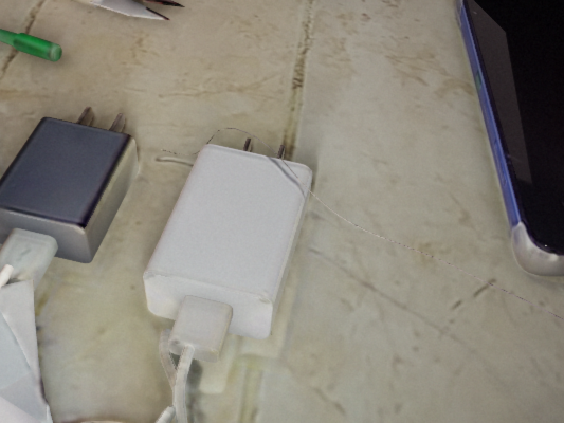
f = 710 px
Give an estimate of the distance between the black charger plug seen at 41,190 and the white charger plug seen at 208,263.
That's roughly 0.063 meters.
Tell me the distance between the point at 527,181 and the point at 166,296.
Estimated: 0.136 meters.
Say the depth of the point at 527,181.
The depth is 0.256 meters.
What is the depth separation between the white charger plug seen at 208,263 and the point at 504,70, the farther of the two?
Around 0.091 meters deeper.
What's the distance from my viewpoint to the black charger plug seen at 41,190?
Close to 0.228 meters.
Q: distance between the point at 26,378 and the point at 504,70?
That's roughly 0.221 meters.
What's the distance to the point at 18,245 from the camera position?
0.222 meters or so.
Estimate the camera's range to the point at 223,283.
That's 0.204 meters.
